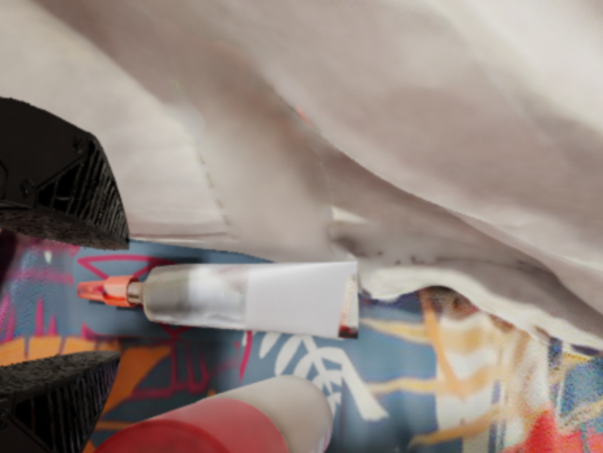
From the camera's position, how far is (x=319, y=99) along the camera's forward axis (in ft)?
0.423

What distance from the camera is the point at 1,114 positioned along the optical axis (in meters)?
0.119

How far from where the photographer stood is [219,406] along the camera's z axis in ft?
0.417

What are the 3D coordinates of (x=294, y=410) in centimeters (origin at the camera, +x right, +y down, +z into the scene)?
(-0.2, 5.5, 16.7)

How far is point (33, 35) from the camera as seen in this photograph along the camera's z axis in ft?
0.559

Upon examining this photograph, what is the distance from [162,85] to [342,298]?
0.112 metres

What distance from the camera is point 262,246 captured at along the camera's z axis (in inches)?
9.48

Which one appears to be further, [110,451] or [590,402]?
[590,402]

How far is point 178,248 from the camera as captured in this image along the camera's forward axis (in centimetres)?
25.9

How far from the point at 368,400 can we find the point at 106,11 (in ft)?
0.572

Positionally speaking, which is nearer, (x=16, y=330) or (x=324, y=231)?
(x=324, y=231)

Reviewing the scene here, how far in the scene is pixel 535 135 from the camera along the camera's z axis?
115mm

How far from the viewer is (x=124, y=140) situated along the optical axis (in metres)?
0.200

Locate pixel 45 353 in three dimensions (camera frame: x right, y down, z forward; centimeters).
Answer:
(-11.8, 5.8, 25.8)

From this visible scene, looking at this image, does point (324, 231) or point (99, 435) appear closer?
point (324, 231)

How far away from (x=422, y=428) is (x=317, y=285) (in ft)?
0.237

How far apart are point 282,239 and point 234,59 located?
0.104 metres
